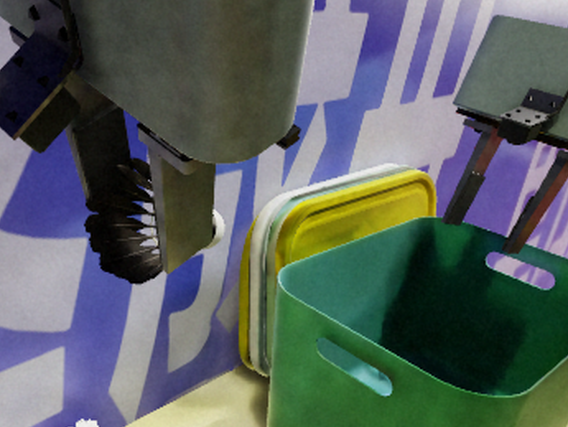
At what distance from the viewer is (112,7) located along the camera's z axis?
0.528 feet

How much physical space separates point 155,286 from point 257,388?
0.733 feet

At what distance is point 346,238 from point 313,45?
237 millimetres

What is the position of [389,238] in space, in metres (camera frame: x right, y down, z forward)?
(0.116, 0.031, 0.711)

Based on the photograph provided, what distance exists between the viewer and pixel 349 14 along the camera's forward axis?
62.9cm

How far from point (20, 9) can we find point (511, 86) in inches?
17.98

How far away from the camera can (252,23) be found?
14.5 cm

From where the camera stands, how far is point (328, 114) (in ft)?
2.207

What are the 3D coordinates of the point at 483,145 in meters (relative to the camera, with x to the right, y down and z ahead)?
(0.174, -0.060, 0.574)

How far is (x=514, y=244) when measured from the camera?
1.823 ft

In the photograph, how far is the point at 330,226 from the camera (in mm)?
694

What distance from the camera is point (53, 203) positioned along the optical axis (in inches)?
16.54

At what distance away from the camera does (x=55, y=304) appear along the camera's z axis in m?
0.458

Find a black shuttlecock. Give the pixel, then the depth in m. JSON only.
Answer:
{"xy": [137, 267], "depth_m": 0.299}
